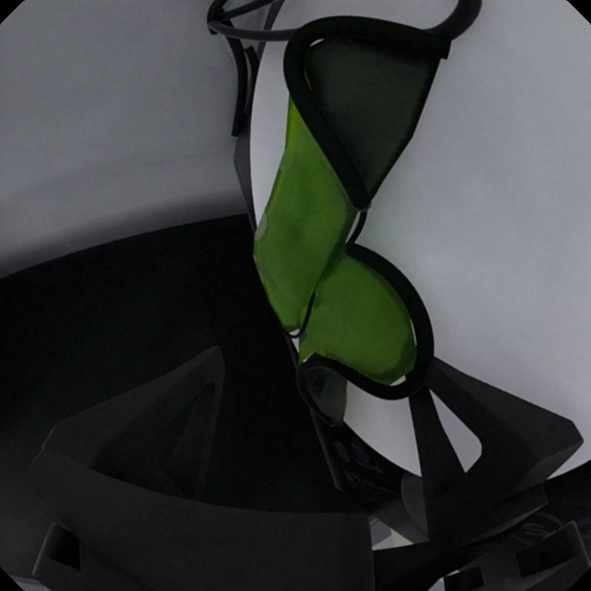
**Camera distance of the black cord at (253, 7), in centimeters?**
The distance between the lens and the black cord at (253, 7) is 9.6 cm.

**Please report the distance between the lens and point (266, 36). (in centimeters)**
In camera coordinates, point (266, 36) has a depth of 9.3 cm.

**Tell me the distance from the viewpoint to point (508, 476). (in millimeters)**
Point (508, 476) appears at a camera distance of 39 mm.

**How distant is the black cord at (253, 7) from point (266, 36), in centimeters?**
The real-world distance between point (266, 36) and the black cord at (253, 7) is approximately 4.1 cm.

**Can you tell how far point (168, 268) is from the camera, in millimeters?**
The z-distance from the camera to point (168, 268) is 385 mm.

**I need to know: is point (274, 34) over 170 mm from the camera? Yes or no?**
no

